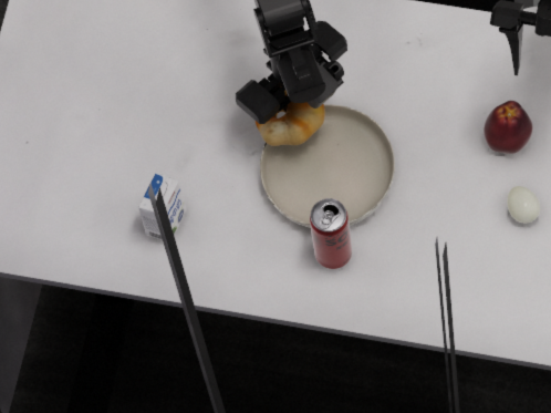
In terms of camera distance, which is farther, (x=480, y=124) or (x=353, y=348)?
(x=353, y=348)

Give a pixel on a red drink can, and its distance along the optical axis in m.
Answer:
[339,231], 4.315 m

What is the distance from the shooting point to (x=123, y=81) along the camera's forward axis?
15.080ft

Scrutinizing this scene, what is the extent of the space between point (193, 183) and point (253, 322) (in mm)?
754

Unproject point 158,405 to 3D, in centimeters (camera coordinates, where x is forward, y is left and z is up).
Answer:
(517.1, 20.7, -35.3)

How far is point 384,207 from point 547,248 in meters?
0.257

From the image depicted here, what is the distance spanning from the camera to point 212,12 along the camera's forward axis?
182.49 inches

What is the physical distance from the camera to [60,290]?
17.308ft

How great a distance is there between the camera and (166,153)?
178.73 inches

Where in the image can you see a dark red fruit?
(512, 128)

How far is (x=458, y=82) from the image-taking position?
455.4 centimetres

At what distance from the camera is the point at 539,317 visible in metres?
4.384

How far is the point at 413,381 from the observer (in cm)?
515.6

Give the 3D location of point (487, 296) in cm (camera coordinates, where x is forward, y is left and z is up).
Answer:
(440.4, -32.0, -13.5)

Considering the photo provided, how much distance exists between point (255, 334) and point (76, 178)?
782mm

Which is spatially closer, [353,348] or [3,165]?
[3,165]

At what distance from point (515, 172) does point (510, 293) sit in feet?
0.664

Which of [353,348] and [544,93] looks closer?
[544,93]

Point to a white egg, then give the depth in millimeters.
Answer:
(521, 208), 4410 millimeters

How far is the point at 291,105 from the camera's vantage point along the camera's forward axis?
4451 millimetres
